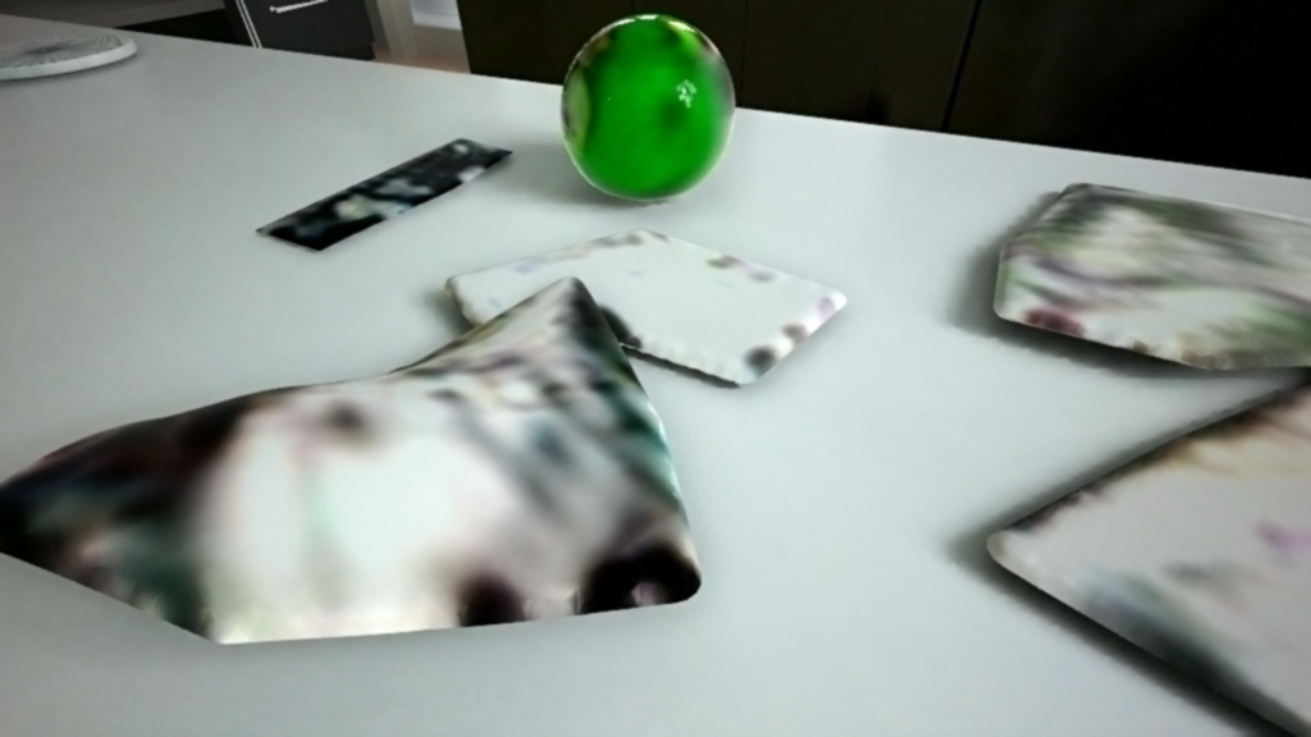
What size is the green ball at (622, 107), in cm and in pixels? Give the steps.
Physical size ≈ 6.2 cm
Edge pixels: (559, 107), (734, 107)
Apparent size = 734 − 559 = 175 px
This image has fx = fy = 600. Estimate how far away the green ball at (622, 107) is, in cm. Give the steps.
Depth = focal length × physical size / apparent size = 600 × 6.2 / 175 = 21.3 cm
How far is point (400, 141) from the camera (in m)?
0.296
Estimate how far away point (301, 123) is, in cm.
32.0
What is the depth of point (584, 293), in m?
0.159
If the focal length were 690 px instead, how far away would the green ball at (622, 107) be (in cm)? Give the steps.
Depth = focal length × physical size / apparent size = 690 × 6.2 / 175 = 24.4 cm
